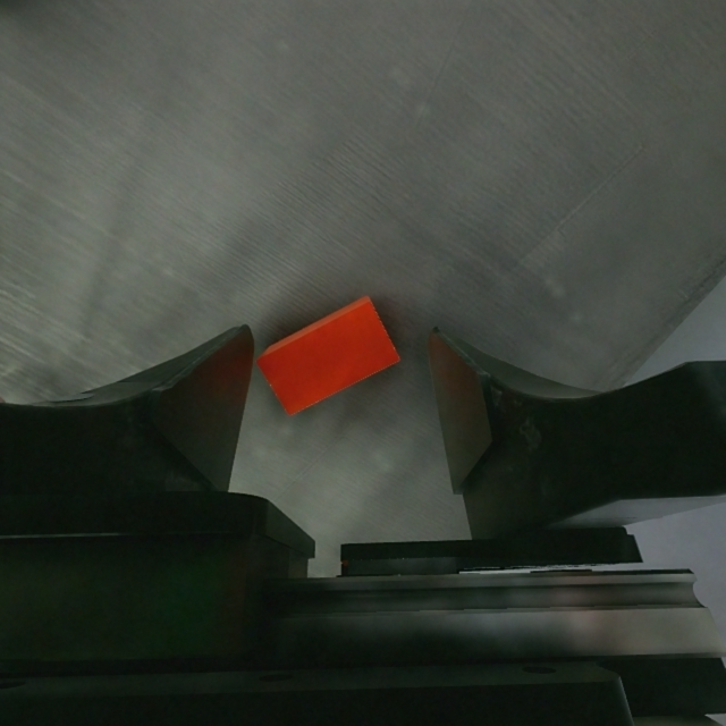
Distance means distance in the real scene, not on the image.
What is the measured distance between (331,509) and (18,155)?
0.199m

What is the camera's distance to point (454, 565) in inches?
2.85

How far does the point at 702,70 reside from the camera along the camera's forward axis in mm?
143

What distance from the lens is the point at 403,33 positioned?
13.7 centimetres

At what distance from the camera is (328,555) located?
0.197m

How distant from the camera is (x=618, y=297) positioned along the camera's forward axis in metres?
0.165

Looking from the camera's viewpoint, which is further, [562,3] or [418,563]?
[562,3]

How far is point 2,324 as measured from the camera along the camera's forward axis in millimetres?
160

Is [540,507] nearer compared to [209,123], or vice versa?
[540,507]

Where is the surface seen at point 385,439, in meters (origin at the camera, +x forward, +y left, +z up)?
(0.180, -0.011, -0.037)

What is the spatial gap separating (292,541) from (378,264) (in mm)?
130

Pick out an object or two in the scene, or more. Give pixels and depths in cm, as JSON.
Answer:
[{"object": "red block", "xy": [337, 351], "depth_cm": 14.3}]

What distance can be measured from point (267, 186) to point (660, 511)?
0.512 feet

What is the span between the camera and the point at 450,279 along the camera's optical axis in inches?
6.34

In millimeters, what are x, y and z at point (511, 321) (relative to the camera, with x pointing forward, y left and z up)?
(167, -66, 19)

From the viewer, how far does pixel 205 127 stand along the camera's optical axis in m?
0.143

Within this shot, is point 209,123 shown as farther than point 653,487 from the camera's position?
Yes

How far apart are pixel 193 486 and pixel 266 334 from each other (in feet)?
0.253
